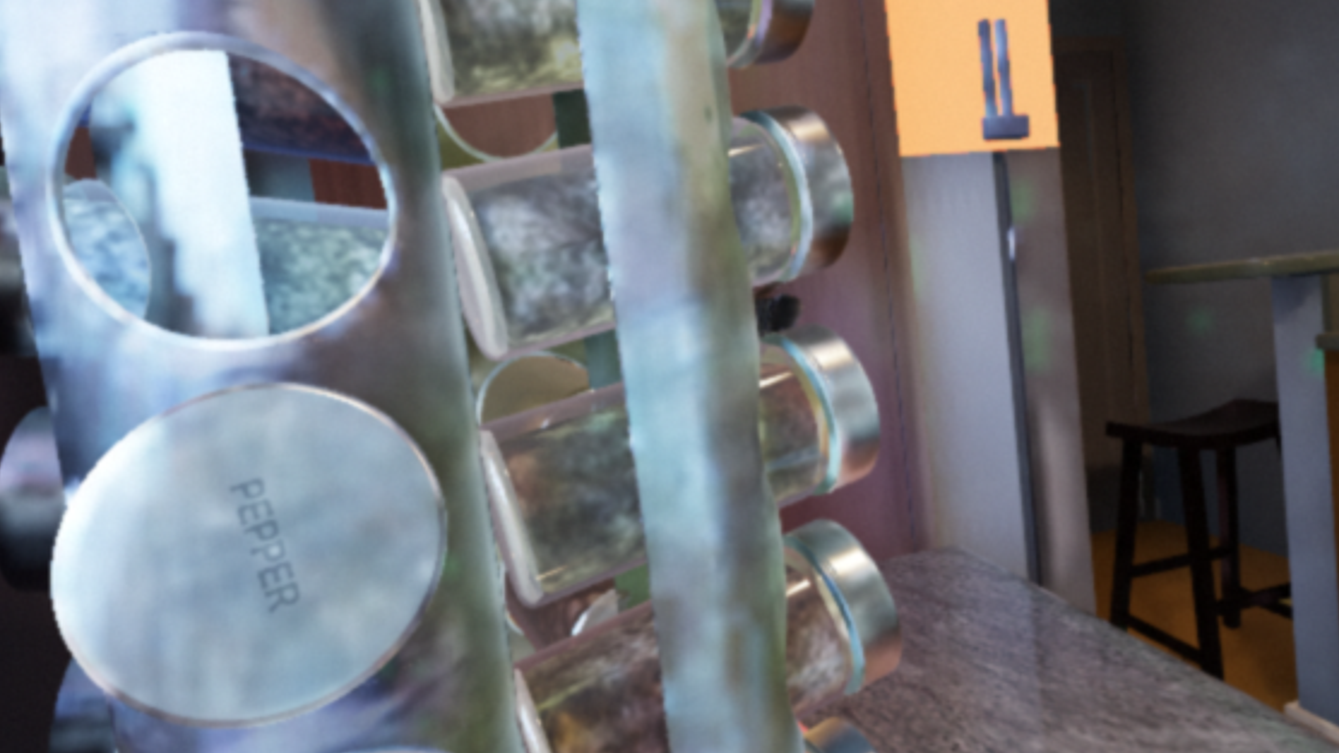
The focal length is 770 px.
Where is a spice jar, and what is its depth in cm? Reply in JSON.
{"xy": [164, 588], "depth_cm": 9.6}
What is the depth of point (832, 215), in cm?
18.8
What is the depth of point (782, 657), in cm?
17.8
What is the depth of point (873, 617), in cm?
19.1
